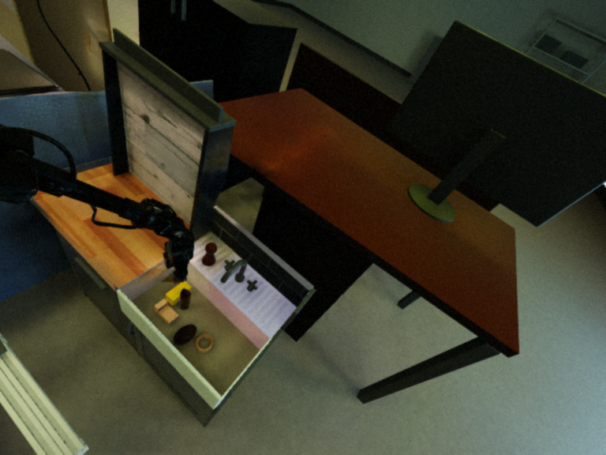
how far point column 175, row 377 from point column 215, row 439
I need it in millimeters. About 309 millimeters
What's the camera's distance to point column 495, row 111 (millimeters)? About 830 millimeters
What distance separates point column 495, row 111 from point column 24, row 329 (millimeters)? About 1705 millimeters
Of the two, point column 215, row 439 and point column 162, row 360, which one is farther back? Point column 215, row 439
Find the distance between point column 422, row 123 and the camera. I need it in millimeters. About 944 millimeters
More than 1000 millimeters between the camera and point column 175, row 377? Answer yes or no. No
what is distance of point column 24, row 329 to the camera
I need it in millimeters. About 896 millimeters
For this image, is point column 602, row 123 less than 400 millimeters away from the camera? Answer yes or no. No
